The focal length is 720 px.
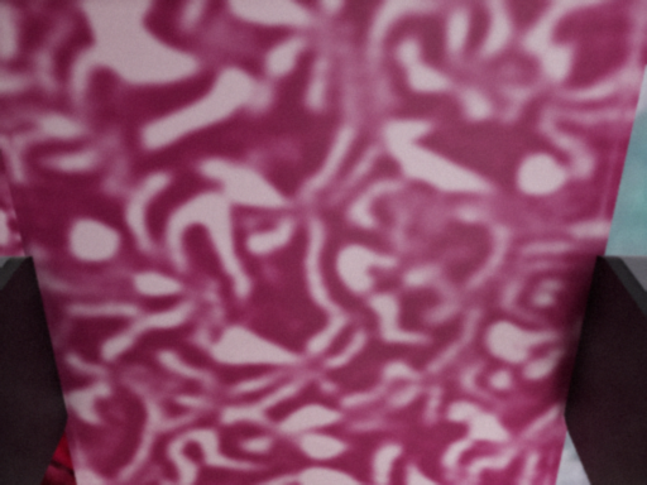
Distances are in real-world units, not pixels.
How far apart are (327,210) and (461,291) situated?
0.054ft

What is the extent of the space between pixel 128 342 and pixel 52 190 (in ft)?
0.060

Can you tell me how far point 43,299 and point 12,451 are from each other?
1.5 centimetres

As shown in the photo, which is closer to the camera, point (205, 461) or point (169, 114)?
point (169, 114)

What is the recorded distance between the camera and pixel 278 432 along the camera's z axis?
0.269 feet

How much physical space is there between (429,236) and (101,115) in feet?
0.106

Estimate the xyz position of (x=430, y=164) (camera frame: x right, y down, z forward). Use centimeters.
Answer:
(1.0, -0.7, 6.6)

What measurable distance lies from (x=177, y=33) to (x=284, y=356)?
35 millimetres

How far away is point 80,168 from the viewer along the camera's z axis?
66 mm

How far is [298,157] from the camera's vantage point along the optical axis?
0.066 meters

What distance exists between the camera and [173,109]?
6.4 centimetres

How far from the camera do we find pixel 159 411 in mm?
80

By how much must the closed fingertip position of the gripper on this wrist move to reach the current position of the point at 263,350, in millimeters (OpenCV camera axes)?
(-6, 1, 1)

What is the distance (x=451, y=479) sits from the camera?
0.086 metres

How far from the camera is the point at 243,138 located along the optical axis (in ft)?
0.213

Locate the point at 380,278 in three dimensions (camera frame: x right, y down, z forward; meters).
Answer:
(0.006, 0.004, 0.072)

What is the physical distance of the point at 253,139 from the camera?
0.214ft

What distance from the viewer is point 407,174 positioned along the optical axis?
0.067 metres

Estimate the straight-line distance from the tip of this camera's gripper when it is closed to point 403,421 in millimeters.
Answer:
15

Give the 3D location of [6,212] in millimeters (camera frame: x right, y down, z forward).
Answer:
(-48, -4, 109)

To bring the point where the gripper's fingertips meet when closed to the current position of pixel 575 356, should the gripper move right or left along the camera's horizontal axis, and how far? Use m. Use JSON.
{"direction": "right", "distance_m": 0.028}
